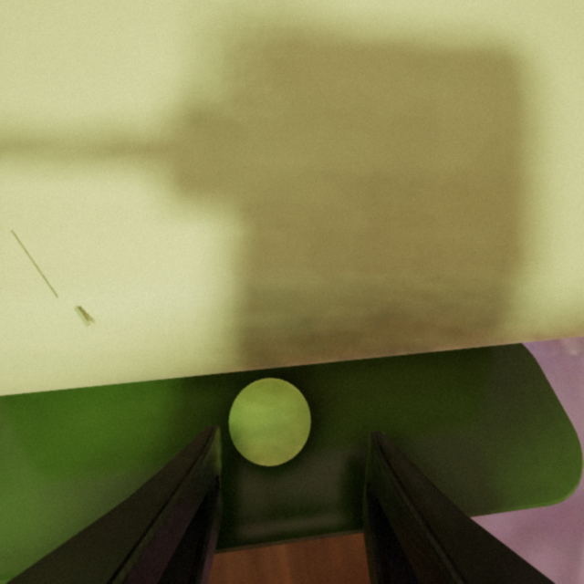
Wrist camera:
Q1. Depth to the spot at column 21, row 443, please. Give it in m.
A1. 0.105 m

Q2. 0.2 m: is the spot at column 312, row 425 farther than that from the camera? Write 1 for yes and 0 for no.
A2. 0

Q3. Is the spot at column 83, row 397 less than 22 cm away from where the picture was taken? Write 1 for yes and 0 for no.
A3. 1

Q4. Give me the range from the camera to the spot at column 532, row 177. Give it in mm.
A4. 60 mm

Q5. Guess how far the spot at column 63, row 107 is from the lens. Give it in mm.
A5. 54 mm

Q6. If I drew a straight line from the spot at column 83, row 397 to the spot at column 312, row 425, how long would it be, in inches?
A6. 3.1 in

